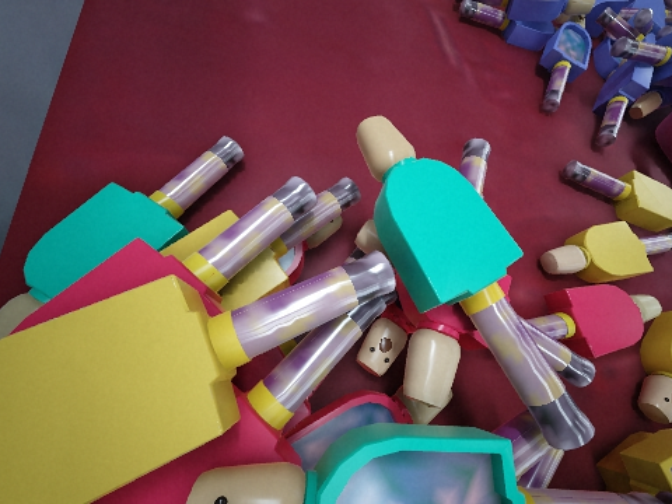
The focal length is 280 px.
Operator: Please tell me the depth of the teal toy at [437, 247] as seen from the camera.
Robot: 12.6 cm
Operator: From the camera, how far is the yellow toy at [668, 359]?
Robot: 20.3 cm
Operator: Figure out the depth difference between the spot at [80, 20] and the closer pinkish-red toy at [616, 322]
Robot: 8.8 cm
